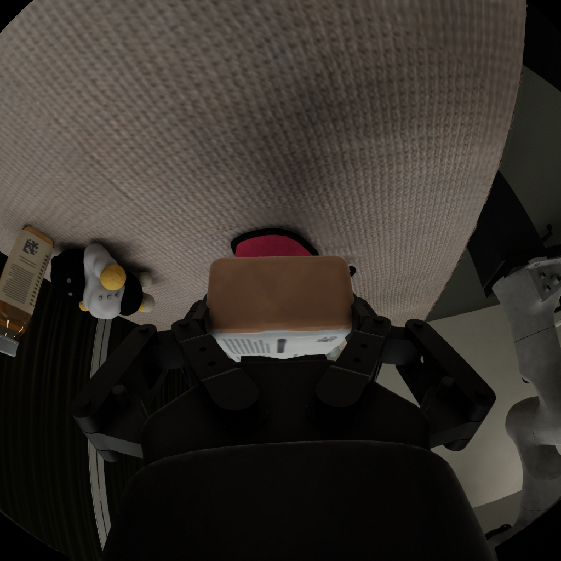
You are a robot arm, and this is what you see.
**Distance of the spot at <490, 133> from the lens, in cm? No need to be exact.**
About 15 cm

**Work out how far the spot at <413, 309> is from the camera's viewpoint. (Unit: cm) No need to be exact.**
About 55 cm

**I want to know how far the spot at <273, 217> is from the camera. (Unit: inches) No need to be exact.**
About 10 in

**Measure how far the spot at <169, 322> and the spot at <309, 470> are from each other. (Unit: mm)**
About 611 mm

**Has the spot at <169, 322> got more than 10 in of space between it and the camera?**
Yes

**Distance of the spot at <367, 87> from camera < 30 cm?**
Yes

